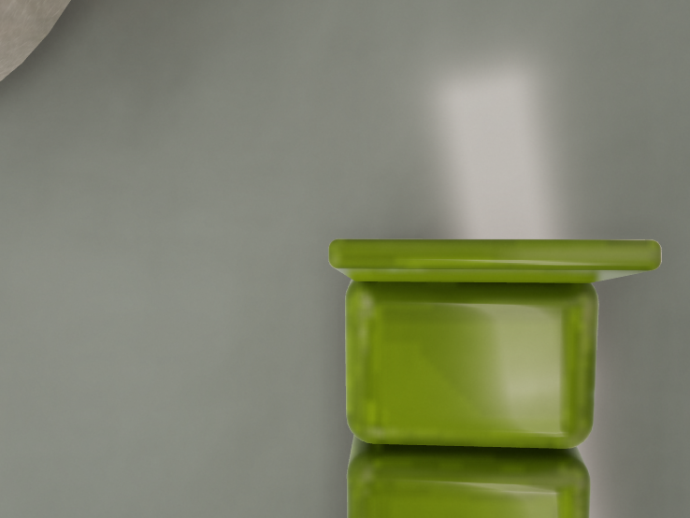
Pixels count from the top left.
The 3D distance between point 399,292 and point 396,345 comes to 0.7 cm.
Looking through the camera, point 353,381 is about 11.2 cm away.
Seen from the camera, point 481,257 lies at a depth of 8.0 cm.
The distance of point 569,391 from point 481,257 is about 3.8 cm.
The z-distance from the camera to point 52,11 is 11.2 cm.
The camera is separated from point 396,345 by 11.0 cm.
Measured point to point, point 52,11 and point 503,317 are 7.3 cm apart.
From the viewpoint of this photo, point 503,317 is 10.8 cm away.
